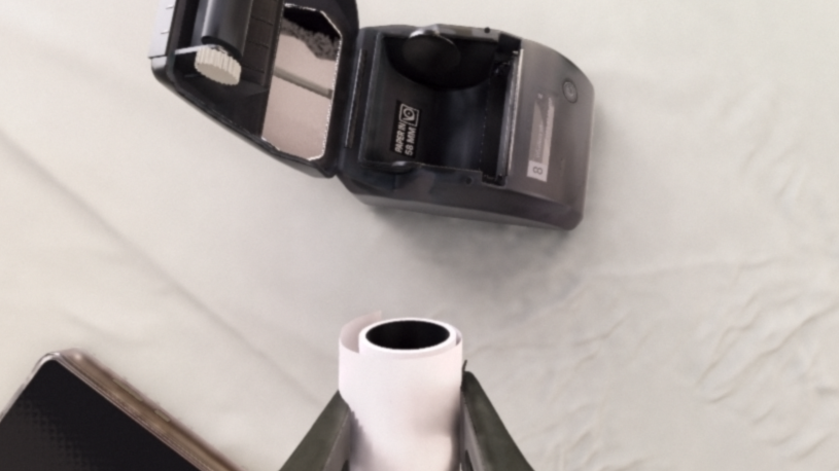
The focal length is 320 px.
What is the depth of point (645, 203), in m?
0.19
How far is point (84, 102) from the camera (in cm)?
19.8
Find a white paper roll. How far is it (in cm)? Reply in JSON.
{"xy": [400, 386], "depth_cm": 7.5}
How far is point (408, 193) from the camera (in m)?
0.15
